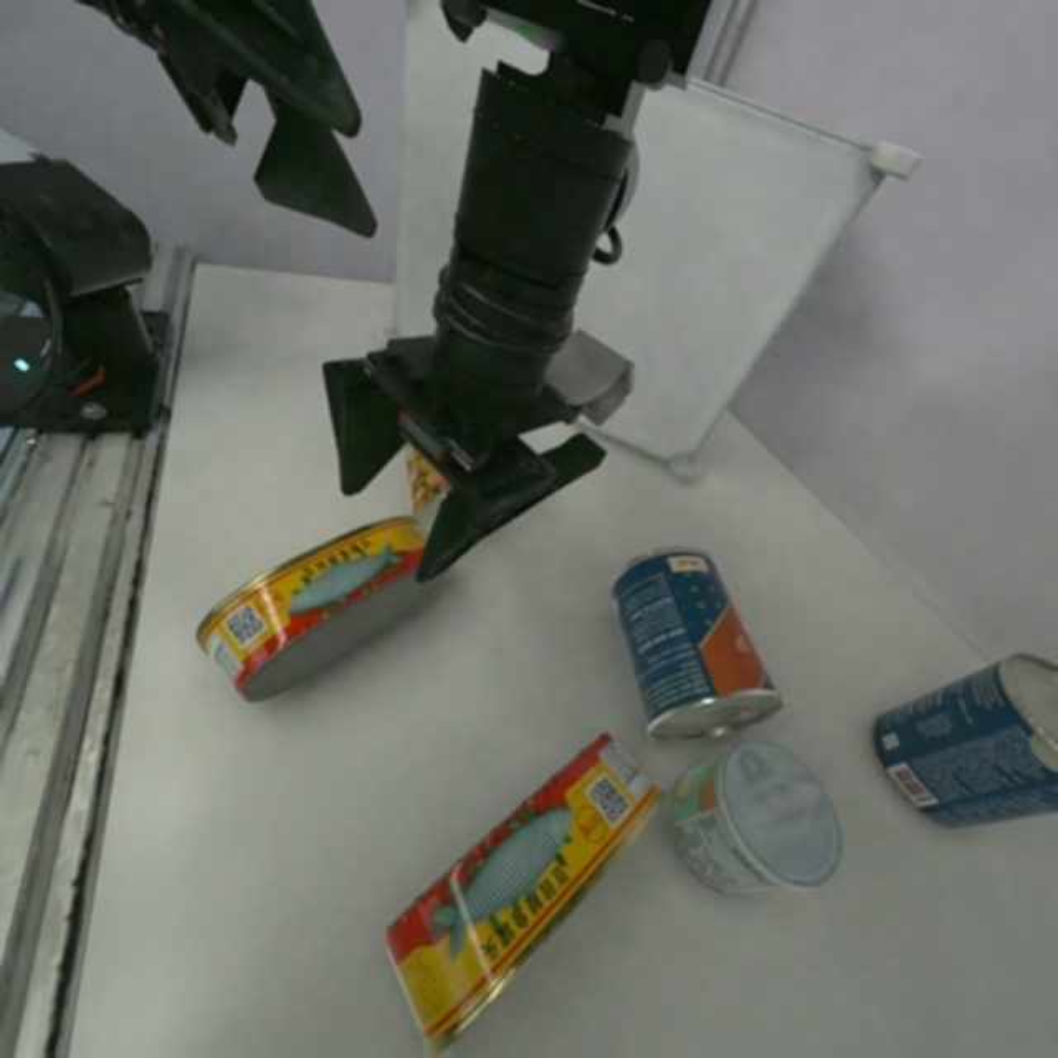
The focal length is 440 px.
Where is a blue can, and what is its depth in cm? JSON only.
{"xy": [987, 762], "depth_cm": 27.9}
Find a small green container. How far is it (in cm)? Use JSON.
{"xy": [693, 842], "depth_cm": 25.3}
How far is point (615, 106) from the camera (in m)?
0.177
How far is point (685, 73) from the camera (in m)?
0.128
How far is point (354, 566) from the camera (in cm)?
26.2
